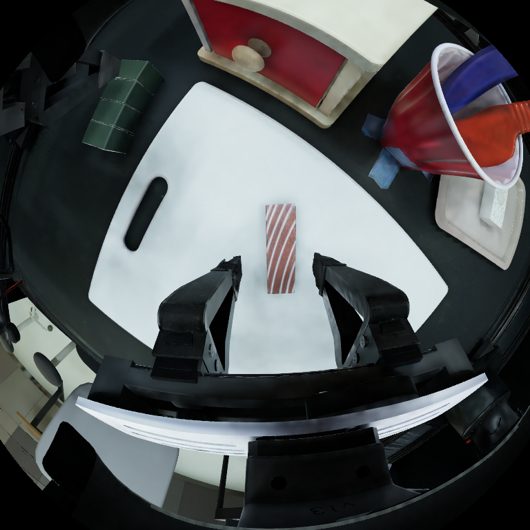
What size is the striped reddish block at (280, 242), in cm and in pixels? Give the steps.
Physical size ≈ 7.6 cm
Endpoints: (280, 204), (280, 293)
Size in pixels = 293 - 204 = 89 px
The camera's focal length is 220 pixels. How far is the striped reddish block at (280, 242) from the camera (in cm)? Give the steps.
Depth = focal length * physical size / size in pixels = 220 * 7.6 / 89 = 18.8 cm
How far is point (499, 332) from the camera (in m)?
0.22
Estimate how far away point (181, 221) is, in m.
0.18
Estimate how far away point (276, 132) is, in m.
0.16
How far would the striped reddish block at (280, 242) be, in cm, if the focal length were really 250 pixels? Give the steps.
Depth = focal length * physical size / size in pixels = 250 * 7.6 / 89 = 21.3 cm
